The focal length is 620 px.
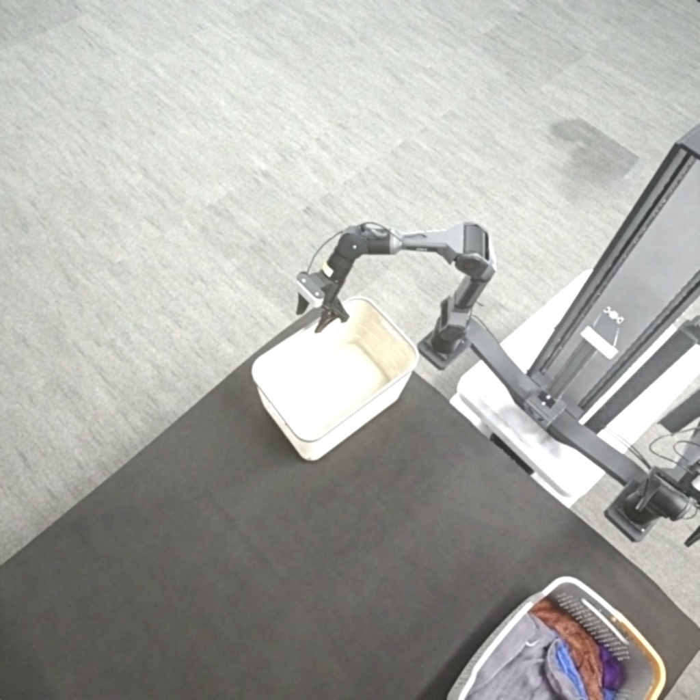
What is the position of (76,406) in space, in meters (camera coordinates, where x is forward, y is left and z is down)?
(2.326, 1.028, 0.212)

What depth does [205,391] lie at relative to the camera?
239.6cm

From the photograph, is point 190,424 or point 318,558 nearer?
point 318,558

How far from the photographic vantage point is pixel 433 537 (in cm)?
146.2

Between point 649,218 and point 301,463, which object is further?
point 301,463

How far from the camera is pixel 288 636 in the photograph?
4.390ft

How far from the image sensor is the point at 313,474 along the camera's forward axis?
4.961 feet

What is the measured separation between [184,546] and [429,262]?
176.3 cm

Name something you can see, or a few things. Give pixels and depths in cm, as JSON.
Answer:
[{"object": "purple cloth", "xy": [612, 677], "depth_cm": 128.8}, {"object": "grey perforated laundry basket", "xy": [644, 674], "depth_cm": 122.3}, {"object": "blue cloth", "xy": [567, 665], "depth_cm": 129.5}, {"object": "cream storage basket", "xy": [297, 371], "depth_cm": 161.3}]

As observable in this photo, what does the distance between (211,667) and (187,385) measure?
1.269 metres

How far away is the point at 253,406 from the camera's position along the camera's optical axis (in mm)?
1584

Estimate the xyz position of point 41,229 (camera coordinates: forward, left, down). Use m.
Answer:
(2.696, 1.344, -0.525)

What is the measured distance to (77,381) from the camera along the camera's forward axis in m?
2.375

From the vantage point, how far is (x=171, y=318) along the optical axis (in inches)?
99.92

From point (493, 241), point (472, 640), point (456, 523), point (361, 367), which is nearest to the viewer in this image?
point (472, 640)

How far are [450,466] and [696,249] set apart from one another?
74.5cm

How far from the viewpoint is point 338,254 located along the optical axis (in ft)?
4.355

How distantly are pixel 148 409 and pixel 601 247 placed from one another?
2.139m
